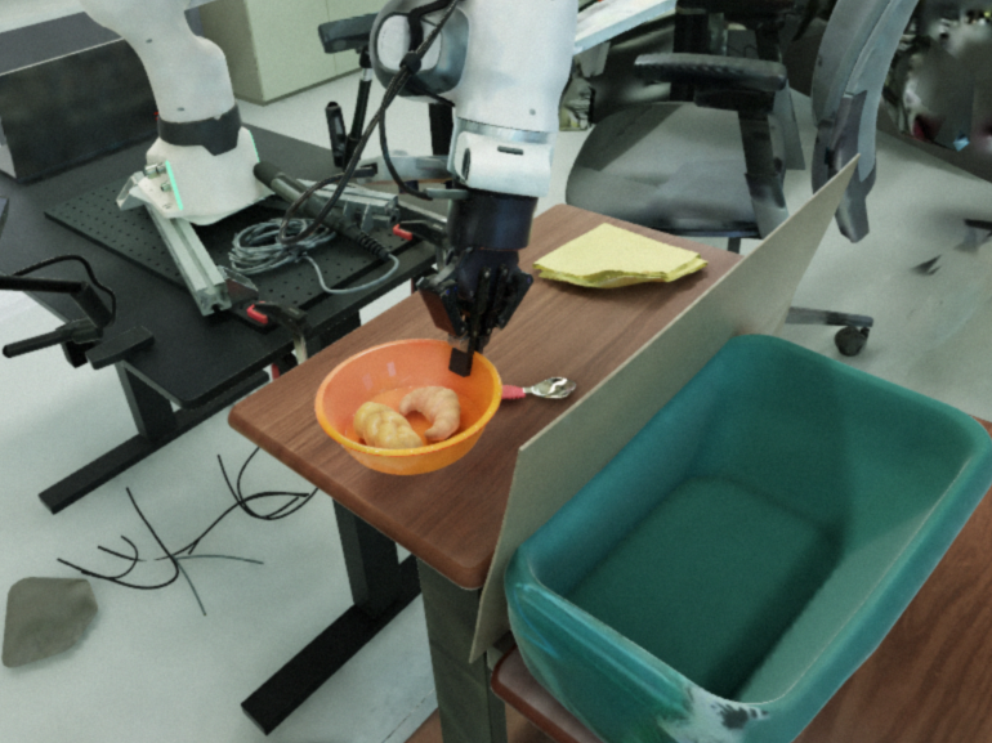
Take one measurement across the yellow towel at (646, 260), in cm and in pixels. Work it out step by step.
Physical size ≈ 18.1 cm
Edge pixels: (555, 249), (704, 267)
Apparent size = √((704 − 555)² + (267 − 249)²) = 150 px
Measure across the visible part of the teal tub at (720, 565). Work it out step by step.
Physical size ≈ 24.6 cm
Edge pixels: (637, 431), (865, 659)
Apparent size = √((865 − 637)² + (659 − 431)²) = 322 px
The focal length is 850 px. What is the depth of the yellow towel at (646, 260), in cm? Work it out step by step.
Distance from the camera = focal length × physical size / apparent size = 850 × 18.1 / 150 = 102.6 cm
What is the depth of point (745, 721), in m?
0.57
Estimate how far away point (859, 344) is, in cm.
204.8
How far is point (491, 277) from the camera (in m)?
0.75
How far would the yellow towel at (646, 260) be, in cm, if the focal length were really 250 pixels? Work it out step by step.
Distance from the camera = focal length × physical size / apparent size = 250 × 18.1 / 150 = 30.2 cm
